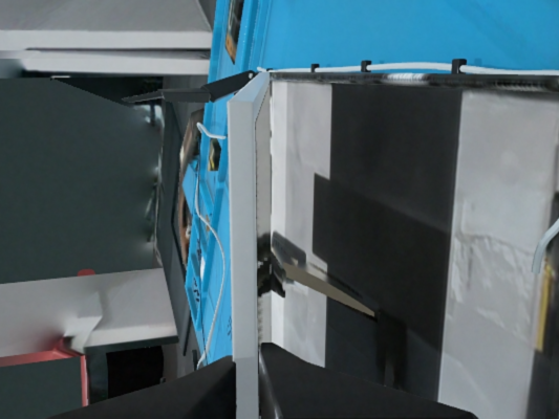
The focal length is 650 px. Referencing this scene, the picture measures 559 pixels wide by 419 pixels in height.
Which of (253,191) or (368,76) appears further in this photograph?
(368,76)

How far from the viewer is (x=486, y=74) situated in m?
0.155

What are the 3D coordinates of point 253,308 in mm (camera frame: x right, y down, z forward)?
(-5, 18, 118)

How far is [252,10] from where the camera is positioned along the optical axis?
0.336m

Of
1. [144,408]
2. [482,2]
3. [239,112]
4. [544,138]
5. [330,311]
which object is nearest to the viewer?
[144,408]

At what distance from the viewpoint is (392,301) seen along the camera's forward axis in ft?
0.707

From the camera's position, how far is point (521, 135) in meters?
0.152

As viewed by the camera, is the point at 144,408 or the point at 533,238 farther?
the point at 533,238

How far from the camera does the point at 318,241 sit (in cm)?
27.4

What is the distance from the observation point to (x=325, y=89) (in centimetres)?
25.7

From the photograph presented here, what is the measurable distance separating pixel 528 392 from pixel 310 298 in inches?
5.46

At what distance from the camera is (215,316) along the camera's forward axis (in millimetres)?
463

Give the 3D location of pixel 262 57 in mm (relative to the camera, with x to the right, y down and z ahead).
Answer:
(-9, -79, 336)

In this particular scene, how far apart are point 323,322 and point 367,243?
5.8 cm

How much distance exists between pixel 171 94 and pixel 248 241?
21.0 cm

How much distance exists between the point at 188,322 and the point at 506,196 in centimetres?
46.2

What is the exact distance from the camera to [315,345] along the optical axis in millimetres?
285
